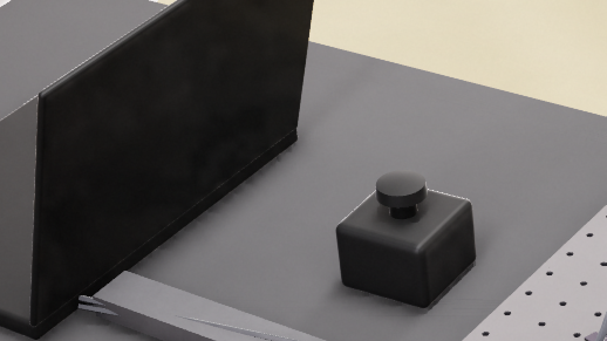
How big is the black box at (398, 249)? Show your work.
Actual size ≈ 10.1 cm
Edge pixels: (362, 291), (449, 194)
Apparent size = √((449 − 362)² + (291 − 194)²) = 130 px
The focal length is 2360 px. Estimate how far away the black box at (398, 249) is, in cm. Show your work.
Distance from the camera = focal length × actual size / apparent size = 2360 × 10.1 / 130 = 183.4 cm
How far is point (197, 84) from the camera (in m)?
1.842
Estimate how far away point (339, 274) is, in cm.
185.4
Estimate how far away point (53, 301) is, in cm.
182.1
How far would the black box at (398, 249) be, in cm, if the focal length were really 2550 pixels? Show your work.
Distance from the camera = focal length × actual size / apparent size = 2550 × 10.1 / 130 = 198.1 cm
